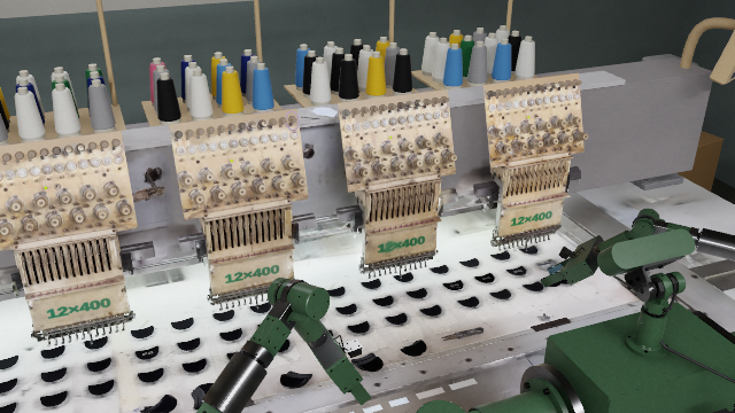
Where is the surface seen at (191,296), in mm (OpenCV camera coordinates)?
(-458, 234, 1898)

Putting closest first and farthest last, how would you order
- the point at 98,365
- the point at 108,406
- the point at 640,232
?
the point at 108,406 → the point at 98,365 → the point at 640,232

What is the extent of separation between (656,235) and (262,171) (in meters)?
0.905

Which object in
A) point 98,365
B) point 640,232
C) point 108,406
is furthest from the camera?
point 640,232

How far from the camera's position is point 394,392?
5.171 feet

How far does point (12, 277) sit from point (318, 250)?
0.823m

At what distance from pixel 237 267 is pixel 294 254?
35.6 cm

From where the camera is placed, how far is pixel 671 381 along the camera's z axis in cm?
110.3

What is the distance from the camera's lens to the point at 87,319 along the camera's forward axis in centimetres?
166.4

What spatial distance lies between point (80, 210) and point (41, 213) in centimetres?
7.8

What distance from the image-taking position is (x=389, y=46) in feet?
6.708

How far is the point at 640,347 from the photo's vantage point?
1.161m

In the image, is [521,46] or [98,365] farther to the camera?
[521,46]

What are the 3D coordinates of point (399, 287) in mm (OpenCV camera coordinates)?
(84, 215, 1943)

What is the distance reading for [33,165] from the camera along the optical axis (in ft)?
5.015

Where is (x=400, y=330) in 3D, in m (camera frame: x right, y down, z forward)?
(0.079, 0.303, 1.773)

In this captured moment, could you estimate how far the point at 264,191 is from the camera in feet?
5.481

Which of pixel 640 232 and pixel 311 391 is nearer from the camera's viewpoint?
pixel 311 391

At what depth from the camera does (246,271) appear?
176.6cm

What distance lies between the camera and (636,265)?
3.621ft

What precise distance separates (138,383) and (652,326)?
3.508 feet

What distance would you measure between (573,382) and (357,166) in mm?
811

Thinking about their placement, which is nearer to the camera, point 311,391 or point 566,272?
point 311,391
